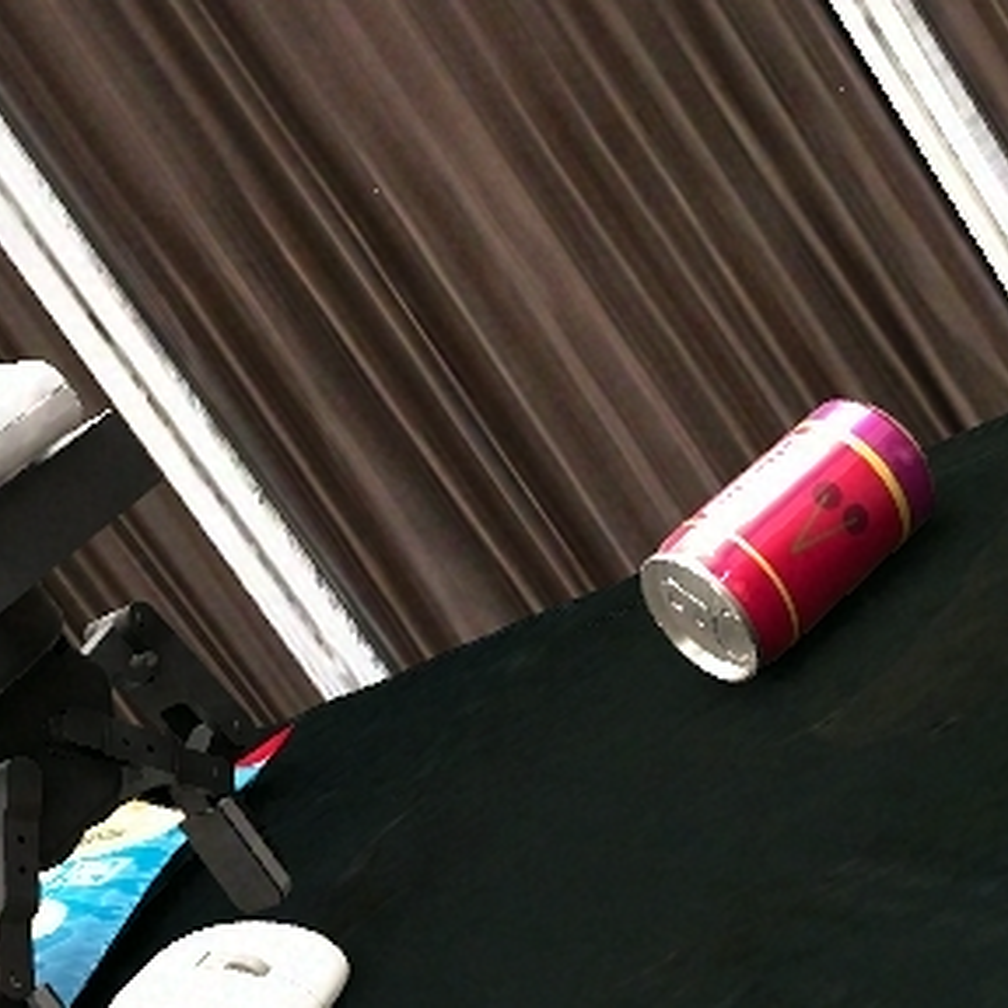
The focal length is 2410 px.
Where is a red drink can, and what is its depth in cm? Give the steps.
Pixel: (848, 519)
Opposite edges: (672, 642), (907, 434)
Span in the image = sqrt((907 - 672)^2 + (642 - 434)^2) = 314 px
Physical span: about 10.0 cm
Distance from the camera = focal length * physical span / span in the image = 2410 * 10.0 / 314 = 76.8 cm
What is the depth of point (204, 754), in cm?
75.7
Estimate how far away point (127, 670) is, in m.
0.76
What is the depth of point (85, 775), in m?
0.72
